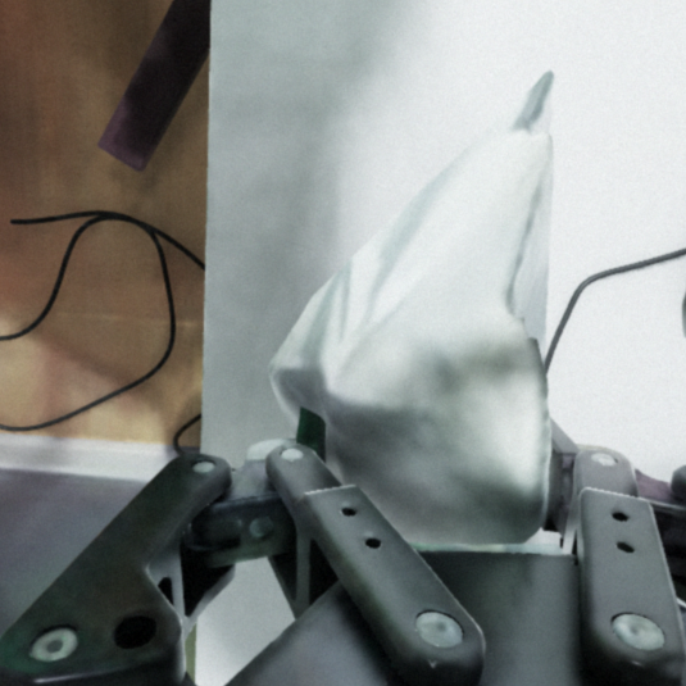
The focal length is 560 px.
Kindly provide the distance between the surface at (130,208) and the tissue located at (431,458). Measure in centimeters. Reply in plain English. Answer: From the surface at (130,208) to the tissue located at (431,458) it is 96.9 cm.
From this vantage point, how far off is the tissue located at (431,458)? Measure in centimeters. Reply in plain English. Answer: The tissue located at (431,458) lies at roughly 11.1 cm from the camera.
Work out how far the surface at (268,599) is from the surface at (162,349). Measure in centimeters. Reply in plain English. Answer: Going straight from the surface at (268,599) to the surface at (162,349) covers 76.4 cm.
